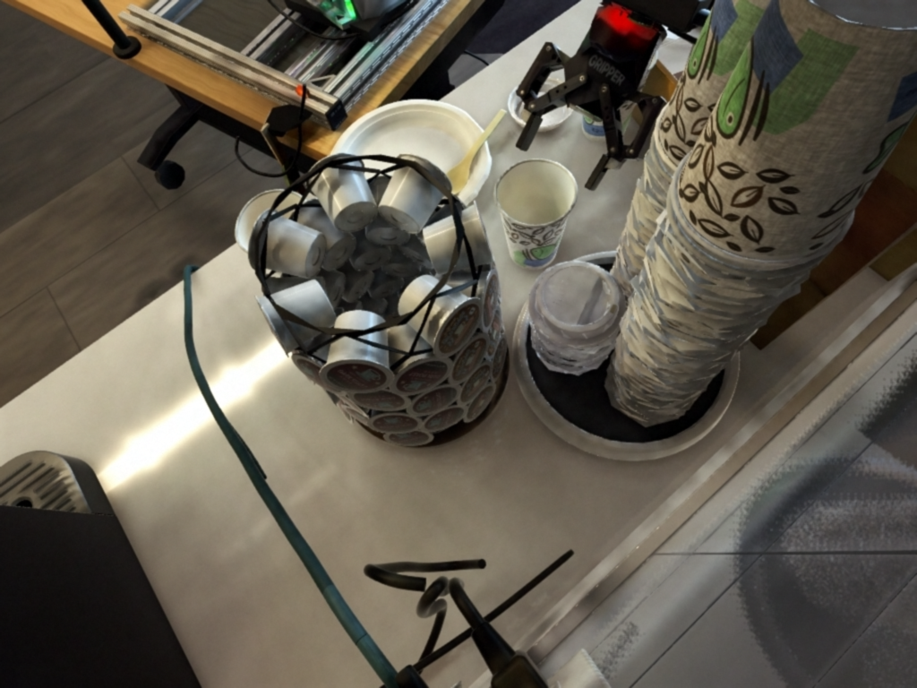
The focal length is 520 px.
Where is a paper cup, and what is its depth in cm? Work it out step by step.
Position in the image: (526, 210)
Edges: (511, 257), (548, 160)
Size in pixels = sqrt((548 - 511)^2 + (257 - 160)^2) = 104 px
True size: about 12.0 cm
Distance from the camera = focal length * true size / size in pixels = 520 * 12.0 / 104 = 60.0 cm
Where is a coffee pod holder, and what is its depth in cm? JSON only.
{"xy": [445, 329], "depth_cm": 34.5}
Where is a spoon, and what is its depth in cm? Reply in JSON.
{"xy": [461, 172], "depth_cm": 69.9}
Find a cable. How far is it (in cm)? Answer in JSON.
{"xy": [321, 580], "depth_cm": 31.8}
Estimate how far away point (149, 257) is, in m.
1.804
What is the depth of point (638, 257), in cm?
44.9
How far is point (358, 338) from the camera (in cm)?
34.1
